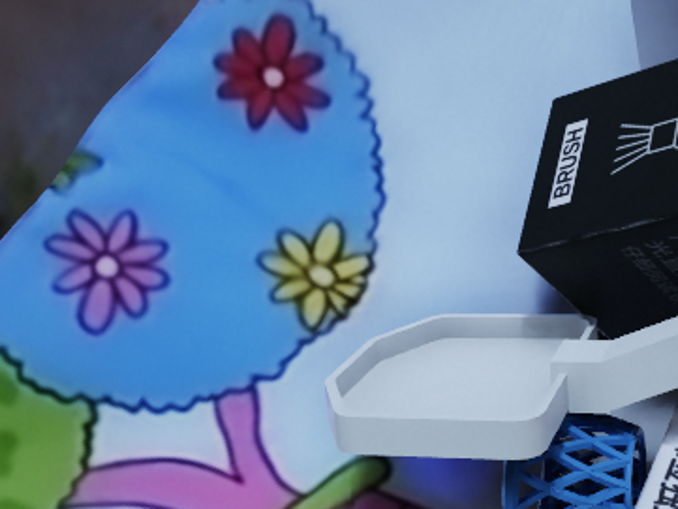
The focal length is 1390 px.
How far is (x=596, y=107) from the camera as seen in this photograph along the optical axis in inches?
10.62

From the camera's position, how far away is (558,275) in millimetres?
264

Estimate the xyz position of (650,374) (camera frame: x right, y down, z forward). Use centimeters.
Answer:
(5.3, 2.0, 23.2)

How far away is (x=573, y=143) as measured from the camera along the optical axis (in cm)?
26.8

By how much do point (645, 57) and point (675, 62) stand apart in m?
0.05

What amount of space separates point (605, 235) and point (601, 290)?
1.9cm

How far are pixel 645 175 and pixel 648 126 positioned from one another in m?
0.01

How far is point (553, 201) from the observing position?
0.26m

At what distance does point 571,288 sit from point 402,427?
61 mm

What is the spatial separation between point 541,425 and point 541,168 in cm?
7.0

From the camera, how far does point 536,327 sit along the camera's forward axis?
0.28 metres

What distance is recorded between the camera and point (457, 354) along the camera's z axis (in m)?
0.27

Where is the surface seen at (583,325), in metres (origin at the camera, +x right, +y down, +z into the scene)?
(0.048, 0.014, 0.271)

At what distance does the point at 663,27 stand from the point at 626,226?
0.07 meters

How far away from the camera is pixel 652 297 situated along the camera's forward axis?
0.26 metres

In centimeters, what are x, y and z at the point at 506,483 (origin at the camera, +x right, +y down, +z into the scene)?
(2.8, 3.9, 23.3)

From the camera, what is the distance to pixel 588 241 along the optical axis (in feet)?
0.83

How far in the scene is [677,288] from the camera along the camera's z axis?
25.7 centimetres
